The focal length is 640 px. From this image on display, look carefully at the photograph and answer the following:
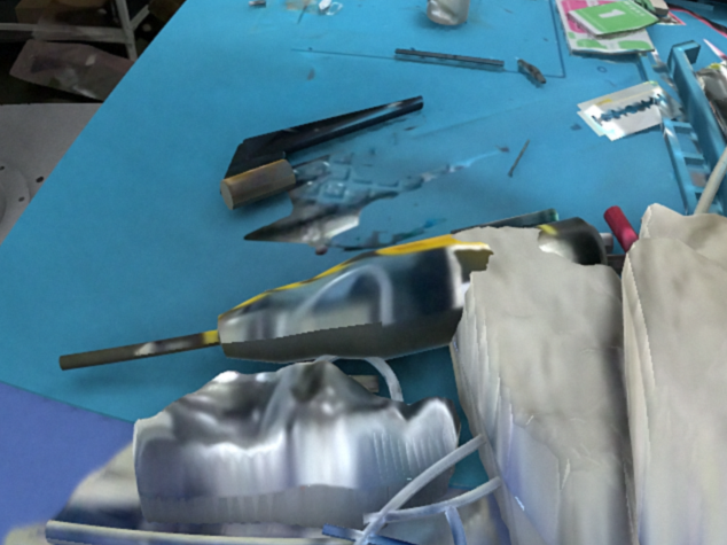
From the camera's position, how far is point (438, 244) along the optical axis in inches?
5.49

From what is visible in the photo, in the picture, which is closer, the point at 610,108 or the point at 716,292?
the point at 716,292

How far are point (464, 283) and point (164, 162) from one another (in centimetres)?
11.2

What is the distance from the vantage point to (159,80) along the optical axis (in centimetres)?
22.6

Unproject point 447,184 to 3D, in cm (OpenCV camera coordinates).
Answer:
(2.6, -2.6, 19.2)

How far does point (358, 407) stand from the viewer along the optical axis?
0.12 metres

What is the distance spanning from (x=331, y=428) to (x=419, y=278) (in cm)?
3.6

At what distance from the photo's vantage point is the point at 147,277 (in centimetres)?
16.6

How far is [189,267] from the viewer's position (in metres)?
0.17

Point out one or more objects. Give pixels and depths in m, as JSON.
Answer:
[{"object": "black yellow handled screwdriver", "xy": [357, 304], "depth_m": 0.134}, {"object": "wipes packet", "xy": [616, 41], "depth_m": 0.244}]

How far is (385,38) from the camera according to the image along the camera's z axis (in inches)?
9.73

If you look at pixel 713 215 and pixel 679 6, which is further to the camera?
pixel 679 6

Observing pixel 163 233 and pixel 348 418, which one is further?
pixel 163 233

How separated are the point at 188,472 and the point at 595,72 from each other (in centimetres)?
20.7

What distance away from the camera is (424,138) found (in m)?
0.21

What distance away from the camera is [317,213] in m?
0.18

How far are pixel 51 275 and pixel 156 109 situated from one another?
7.9 cm

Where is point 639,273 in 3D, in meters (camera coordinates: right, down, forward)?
(0.052, 0.001, 0.115)
